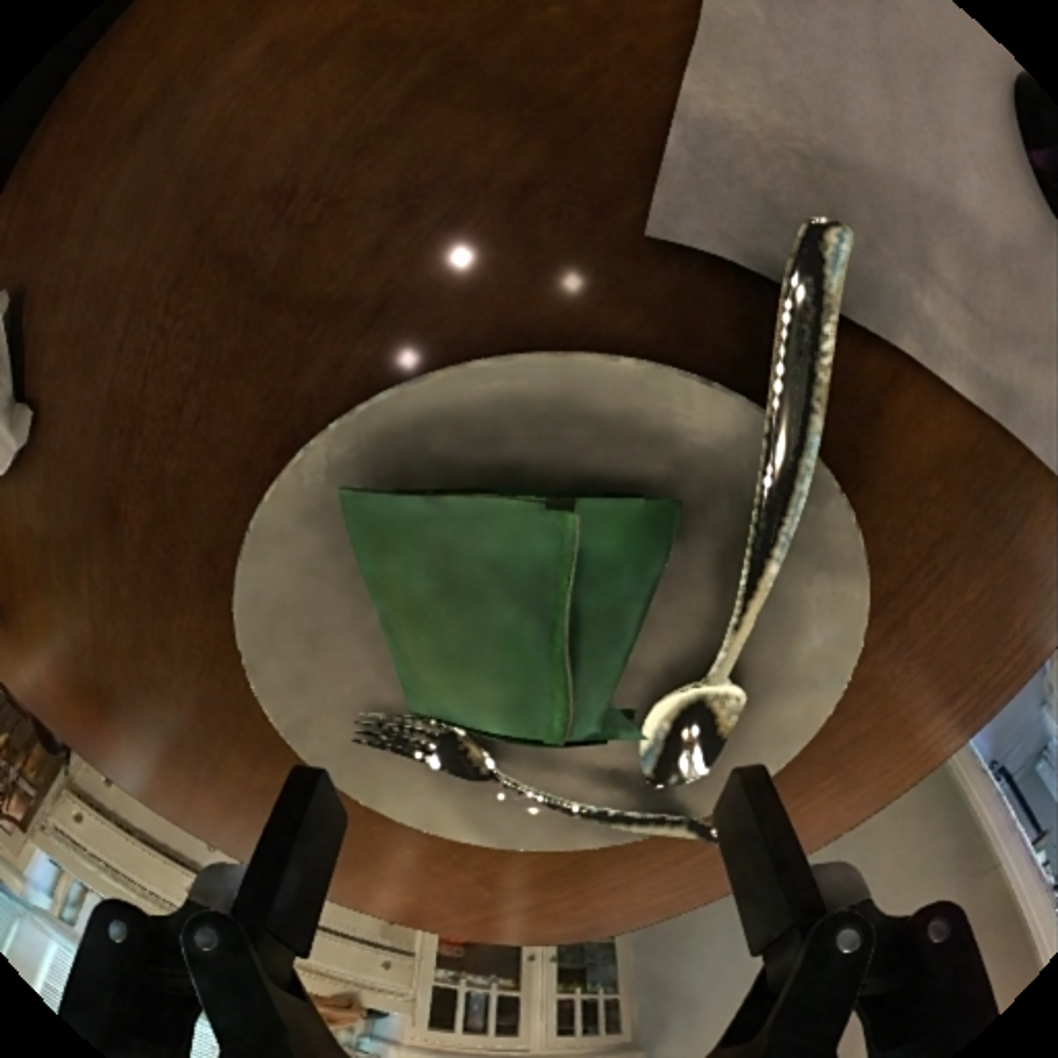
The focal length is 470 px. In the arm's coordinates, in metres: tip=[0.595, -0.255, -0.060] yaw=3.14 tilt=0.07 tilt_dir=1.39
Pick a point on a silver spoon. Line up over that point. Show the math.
Silver spoon: pixel (796, 389)
Where the gripper would land: (529, 668)
Gap right in the image ~ 0.061 m
Gap up in the image ~ 0.077 m
Image right, in the arm's axes = (cos(yaw), sin(yaw)) = (cos(3.14), sin(3.14)) = (-1.000, 0.002)
Image up, in the arm's axes = (-sin(yaw), cos(yaw)) = (-0.002, -1.000)
Move = gap right * image right + gap up * image up = 0.061 * (-1.000, 0.002) + 0.077 * (-0.002, -1.000) = (-0.061, -0.077) m
Target = tip + move = (0.595, -0.255) + (-0.061, -0.077) = (0.534, -0.332) m
Length of the move = sqrt((-0.061)**2 + (-0.077)**2) = 0.098 m
Lined up already (within 0.02 m)? 0.098 >= 0.02, so no
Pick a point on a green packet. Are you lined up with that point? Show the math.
Green packet: pixel (544, 623)
Where the gripper would land: (529, 668)
Gap right in the image ~ 0.004 m
Gap up in the image ~ 0.014 m
Image right, in the arm's axes = (cos(yaw), sin(yaw)) = (cos(3.14), sin(3.14)) = (-1.000, 0.002)
Image up, in the arm's axes = (-sin(yaw), cos(yaw)) = (-0.002, -1.000)
Move = gap right * image right + gap up * image up = 0.004 * (-1.000, 0.002) + 0.014 * (-0.002, -1.000) = (-0.004, -0.014) m
Target = tip + move = (0.595, -0.255) + (-0.004, -0.014) = (0.591, -0.269) m
Length of the move = sqrt((-0.004)**2 + (-0.014)**2) = 0.015 m
Lined up (within 0.02 m)? 0.015 < 0.02, so yes
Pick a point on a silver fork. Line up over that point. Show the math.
Silver fork: pixel (455, 761)
Where the gripper would land: (529, 668)
Gap right in the image ~ -0.033 m
Gap up in the image ~ -0.081 m
Image right, in the arm's axes = (cos(yaw), sin(yaw)) = (cos(3.14), sin(3.14)) = (-1.000, 0.002)
Image up, in the arm's axes = (-sin(yaw), cos(yaw)) = (-0.002, -1.000)
Move = gap right * image right + gap up * image up = -0.033 * (-1.000, 0.002) + (-0.081) * (-0.002, -1.000) = (0.033, 0.081) m
Target = tip + move = (0.595, -0.255) + (0.033, 0.081) = (0.628, -0.174) m
Length of the move = sqrt(0.033**2 + 0.081**2) = 0.087 m
Lined up already (within 0.02 m)? 0.087 >= 0.02, so no
